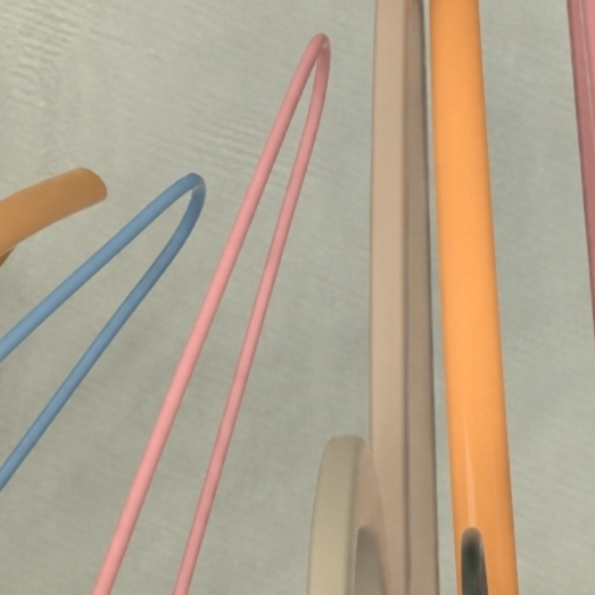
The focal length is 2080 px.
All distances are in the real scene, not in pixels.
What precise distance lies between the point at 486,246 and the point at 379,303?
2.5 centimetres

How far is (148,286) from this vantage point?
1.788ft

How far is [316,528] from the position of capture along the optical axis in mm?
306

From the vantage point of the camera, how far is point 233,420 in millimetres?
547

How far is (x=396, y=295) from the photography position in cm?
43.3

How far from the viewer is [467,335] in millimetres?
414

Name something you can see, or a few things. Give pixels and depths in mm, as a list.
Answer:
- orange hanger (476, 329): 414 mm
- beige hanger (397, 551): 409 mm
- pink hanger (249, 345): 551 mm
- blue wire hanger (138, 224): 504 mm

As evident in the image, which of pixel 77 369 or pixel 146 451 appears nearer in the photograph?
pixel 146 451

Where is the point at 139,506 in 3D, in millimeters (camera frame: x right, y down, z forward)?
(-34, 46, 453)

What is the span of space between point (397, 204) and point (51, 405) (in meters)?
0.139

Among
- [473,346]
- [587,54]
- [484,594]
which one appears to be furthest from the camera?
[587,54]

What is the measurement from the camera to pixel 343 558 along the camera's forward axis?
30.1 centimetres

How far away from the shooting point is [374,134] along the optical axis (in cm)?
45.6

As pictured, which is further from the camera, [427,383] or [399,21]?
[427,383]

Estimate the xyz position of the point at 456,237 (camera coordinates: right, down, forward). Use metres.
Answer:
(0.033, -0.012, 0.427)

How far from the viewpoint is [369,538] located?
346mm

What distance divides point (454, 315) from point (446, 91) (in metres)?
0.062

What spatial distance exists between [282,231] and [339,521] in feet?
0.844
